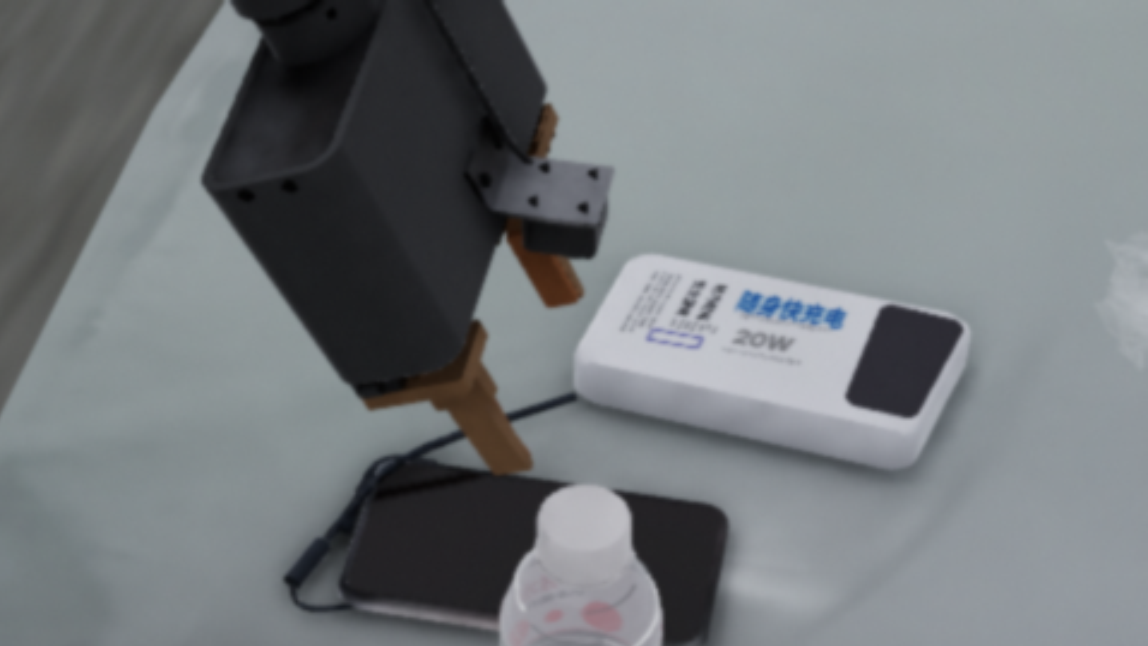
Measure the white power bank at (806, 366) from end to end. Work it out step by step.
Physical size ≈ 15.8 cm
Opposite edges: (594, 319), (948, 398)
Apparent size = √((948 - 594)² + (398 - 319)²) = 363 px
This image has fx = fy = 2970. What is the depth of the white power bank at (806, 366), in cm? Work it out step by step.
Distance = focal length × physical size / apparent size = 2970 × 15.8 / 363 = 129.3 cm
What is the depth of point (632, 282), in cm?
133.1
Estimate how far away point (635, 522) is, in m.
1.259
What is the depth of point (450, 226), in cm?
91.9
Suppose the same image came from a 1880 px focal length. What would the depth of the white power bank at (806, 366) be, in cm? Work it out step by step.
Distance = focal length × physical size / apparent size = 1880 × 15.8 / 363 = 81.8 cm
